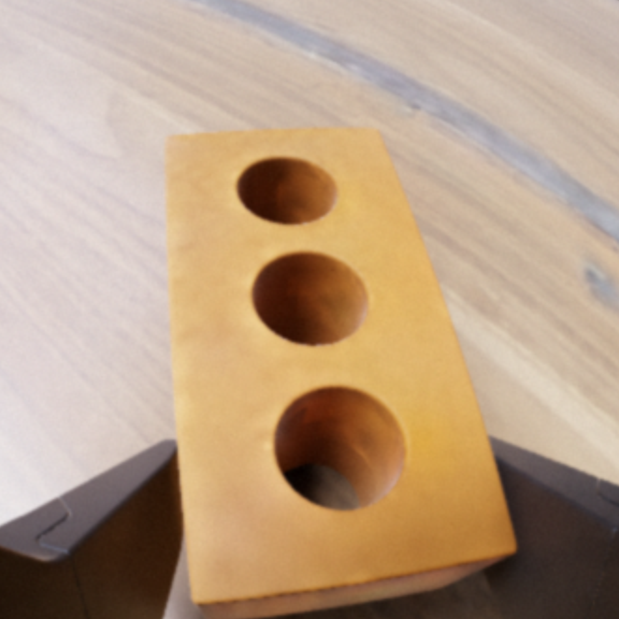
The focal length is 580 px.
Prompt: distance from camera to point (x=556, y=528)?
[a] 101 millimetres [b] 70 millimetres
Response: [b] 70 millimetres

Prompt: Estimate the camera's range to the brown block located at (x=315, y=229).
[a] 194 millimetres [b] 111 millimetres
Response: [b] 111 millimetres

Prompt: Report the depth value at point (x=169, y=548).
[a] 87 millimetres [b] 189 millimetres [c] 40 millimetres [d] 407 millimetres
Response: [a] 87 millimetres

Prompt: Which is further into the scene, point (x=300, y=507) or point (x=199, y=191)?
[a] point (x=300, y=507) [b] point (x=199, y=191)
Response: [b] point (x=199, y=191)

Prompt: what's the real distance point (x=120, y=532) to the brown block located at (x=315, y=229)
[a] 67 millimetres [b] 101 millimetres [c] 29 millimetres [d] 44 millimetres
Response: [a] 67 millimetres

Prompt: Is point (x=532, y=201) at a shallower depth than point (x=120, y=532)?
[a] Yes [b] No
Response: [b] No

Prompt: please estimate depth for point (x=58, y=580)
[a] 51 millimetres [b] 29 millimetres [c] 91 millimetres
Response: [a] 51 millimetres

